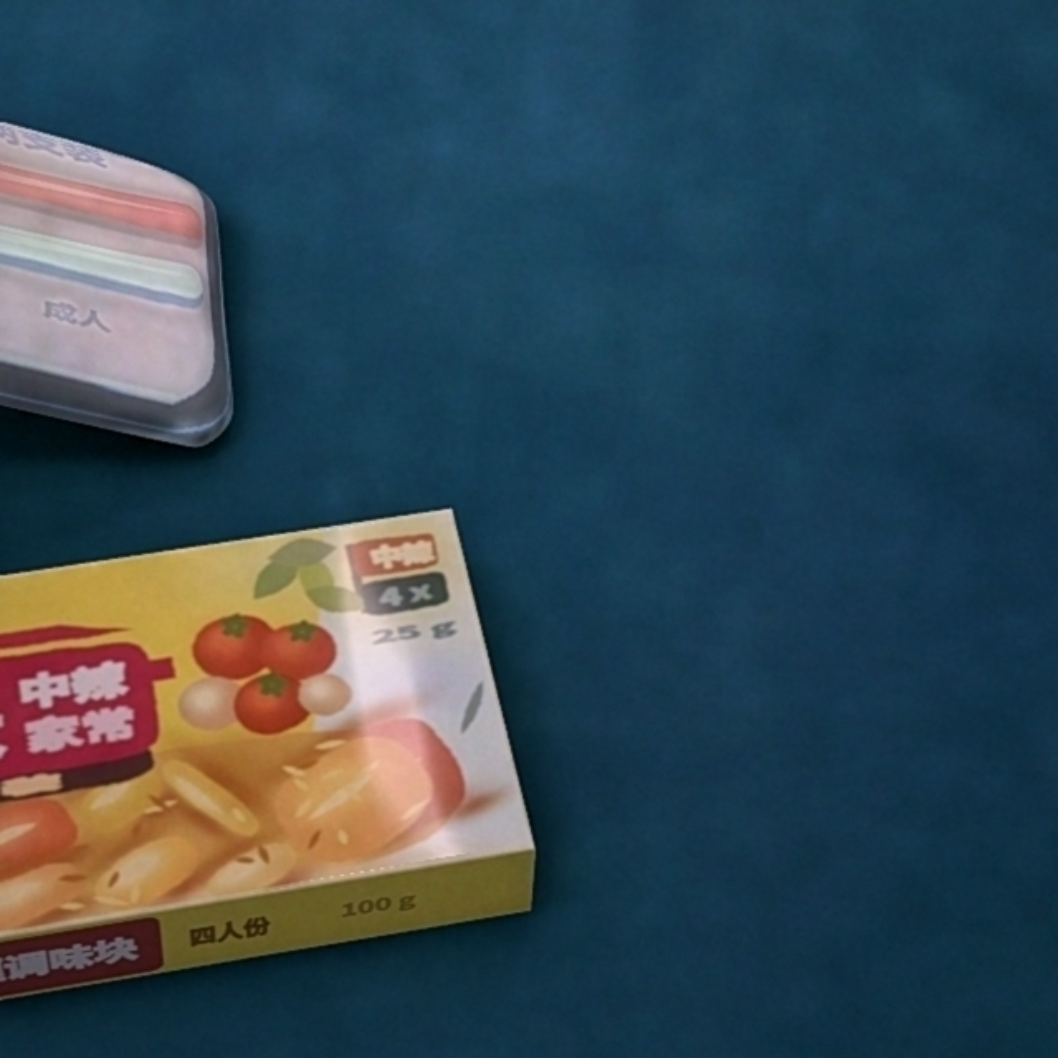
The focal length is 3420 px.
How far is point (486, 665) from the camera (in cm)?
60.9
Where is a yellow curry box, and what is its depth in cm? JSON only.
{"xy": [181, 734], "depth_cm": 59.8}
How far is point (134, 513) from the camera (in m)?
0.654
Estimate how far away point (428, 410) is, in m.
0.671
